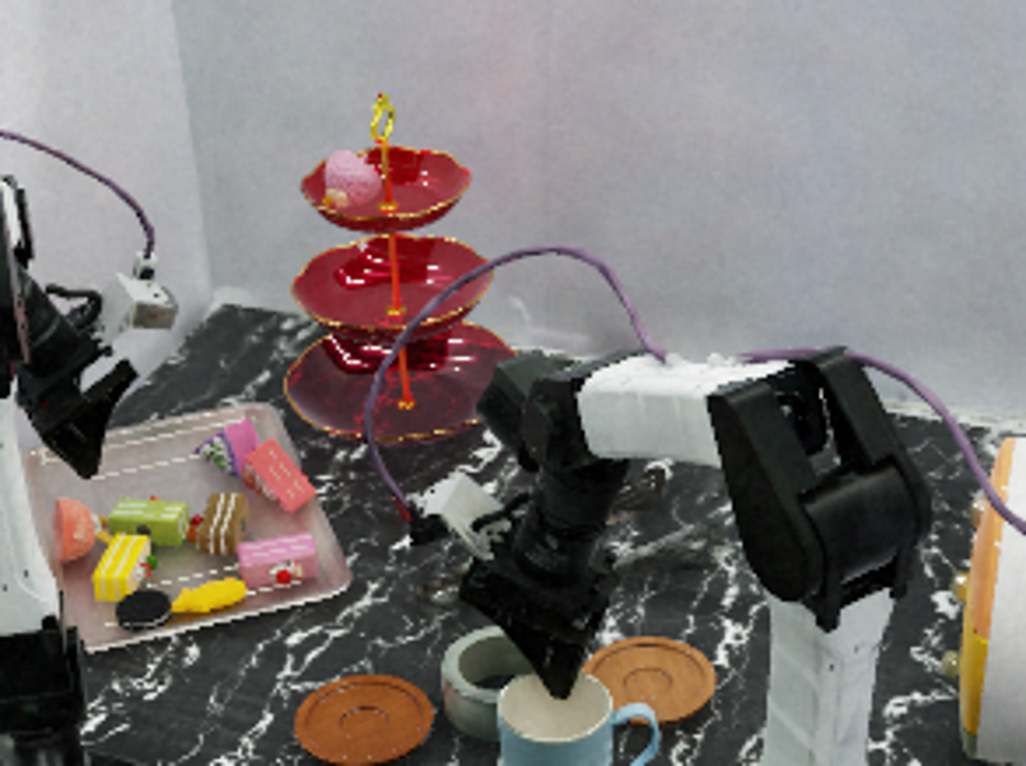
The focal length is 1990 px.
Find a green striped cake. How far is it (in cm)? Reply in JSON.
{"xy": [148, 515], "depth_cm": 180.6}
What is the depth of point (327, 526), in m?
1.812
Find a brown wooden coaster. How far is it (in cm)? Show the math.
Location: (369, 715)
Opposite edges: (294, 722), (433, 722)
Size in pixels = 433 - 294 = 139 px
Real size ~ 11.2 cm
Distance = focal length * real size / size in pixels = 1990 * 11.2 / 139 = 160.3 cm
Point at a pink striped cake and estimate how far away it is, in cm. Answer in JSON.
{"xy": [295, 554], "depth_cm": 175.0}
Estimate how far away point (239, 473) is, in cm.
190.0
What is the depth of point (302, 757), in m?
1.571
